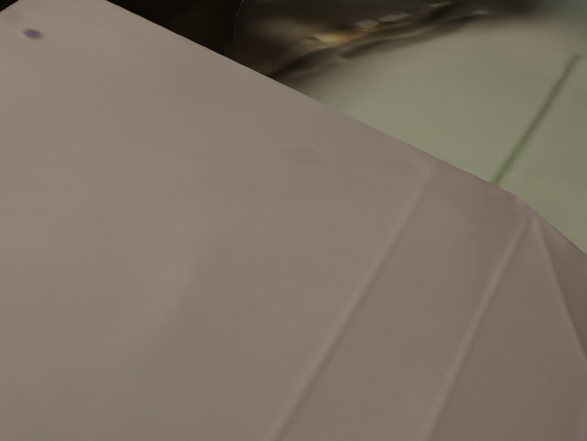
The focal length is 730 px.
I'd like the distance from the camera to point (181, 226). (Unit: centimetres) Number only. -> 16.6
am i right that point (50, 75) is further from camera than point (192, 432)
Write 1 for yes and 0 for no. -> 1
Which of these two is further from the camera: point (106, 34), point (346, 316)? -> point (106, 34)
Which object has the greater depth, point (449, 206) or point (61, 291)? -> point (449, 206)
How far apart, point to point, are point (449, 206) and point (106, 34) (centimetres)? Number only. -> 10.7
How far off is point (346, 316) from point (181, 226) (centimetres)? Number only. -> 4.3
